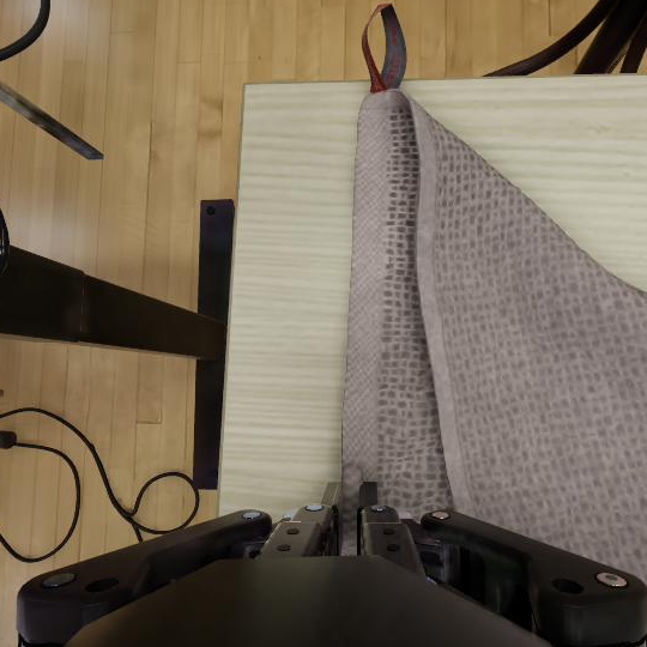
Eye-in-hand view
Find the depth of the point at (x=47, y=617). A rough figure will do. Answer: 8 cm.
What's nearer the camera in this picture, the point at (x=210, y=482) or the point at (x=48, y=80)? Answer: The point at (x=210, y=482).
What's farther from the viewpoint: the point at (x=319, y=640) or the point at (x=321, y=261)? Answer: The point at (x=321, y=261).
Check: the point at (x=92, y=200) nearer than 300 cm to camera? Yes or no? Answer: Yes.
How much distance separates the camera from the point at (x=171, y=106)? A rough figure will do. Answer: 107 cm.
